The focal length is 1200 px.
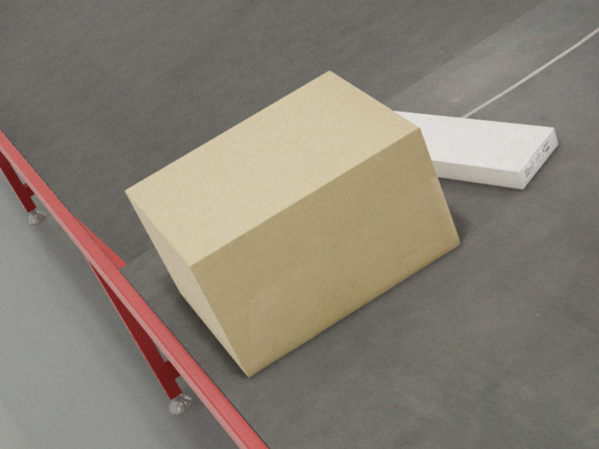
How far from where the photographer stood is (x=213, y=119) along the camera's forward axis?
3079 millimetres

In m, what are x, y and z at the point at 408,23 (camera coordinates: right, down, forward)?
(0.281, -0.520, 3.113)

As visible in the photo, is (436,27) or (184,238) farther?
(436,27)

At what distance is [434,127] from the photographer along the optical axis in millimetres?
2591

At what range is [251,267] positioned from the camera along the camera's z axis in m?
2.123

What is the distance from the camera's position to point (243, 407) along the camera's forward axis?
2.162 m

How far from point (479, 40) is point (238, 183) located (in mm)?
953

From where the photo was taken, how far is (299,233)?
2.139 meters

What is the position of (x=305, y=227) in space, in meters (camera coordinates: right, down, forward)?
(0.011, 0.005, 2.139)

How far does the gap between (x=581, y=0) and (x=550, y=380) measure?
49.57 inches

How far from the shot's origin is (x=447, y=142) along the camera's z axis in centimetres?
252.5

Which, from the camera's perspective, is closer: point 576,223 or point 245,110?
point 576,223

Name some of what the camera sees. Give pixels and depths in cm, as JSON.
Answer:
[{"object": "brown cardboard box", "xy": [273, 272], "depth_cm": 214.9}]

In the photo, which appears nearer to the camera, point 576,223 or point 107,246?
point 576,223

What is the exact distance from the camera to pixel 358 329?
7.279ft

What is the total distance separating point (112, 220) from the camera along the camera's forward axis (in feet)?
9.373

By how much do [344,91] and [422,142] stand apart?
0.253 m

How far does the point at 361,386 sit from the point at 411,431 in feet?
0.527
